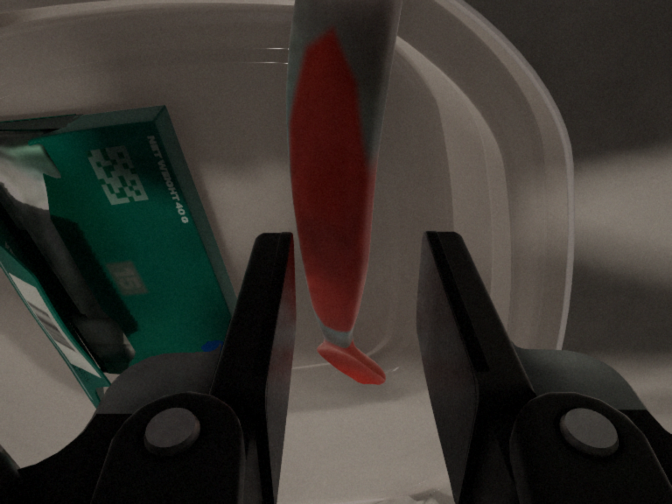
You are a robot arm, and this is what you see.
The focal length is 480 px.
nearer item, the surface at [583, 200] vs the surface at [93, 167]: the surface at [93, 167]
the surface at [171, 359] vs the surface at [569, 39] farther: the surface at [569, 39]
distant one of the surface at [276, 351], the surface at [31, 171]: the surface at [31, 171]
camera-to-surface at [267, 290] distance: 7 centimetres
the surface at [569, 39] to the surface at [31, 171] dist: 13 centimetres
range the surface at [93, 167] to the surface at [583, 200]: 13 centimetres
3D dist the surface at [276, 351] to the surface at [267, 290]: 1 centimetre
